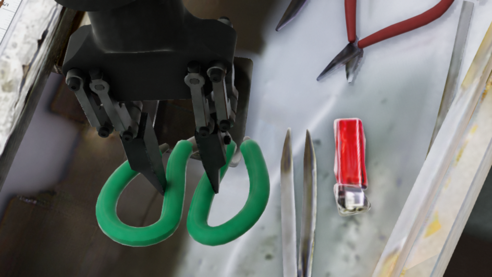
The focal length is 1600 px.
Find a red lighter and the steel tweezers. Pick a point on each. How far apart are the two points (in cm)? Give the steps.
Red lighter: pixel (353, 139), depth ≈ 120.7 cm
Steel tweezers: pixel (288, 166), depth ≈ 120.2 cm
Gap across the image ≈ 5.4 cm
Depth gap = 120.7 - 120.2 = 0.5 cm
Distance = √(gap across the image² + depth gap²) = √(5.4² + 0.5²) = 5.4 cm
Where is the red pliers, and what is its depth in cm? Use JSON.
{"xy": [355, 56], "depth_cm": 123.1}
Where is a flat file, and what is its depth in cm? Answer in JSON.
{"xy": [464, 10], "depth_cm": 124.8}
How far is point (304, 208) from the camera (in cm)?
119.3
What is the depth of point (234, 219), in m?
0.897
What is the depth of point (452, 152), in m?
1.151
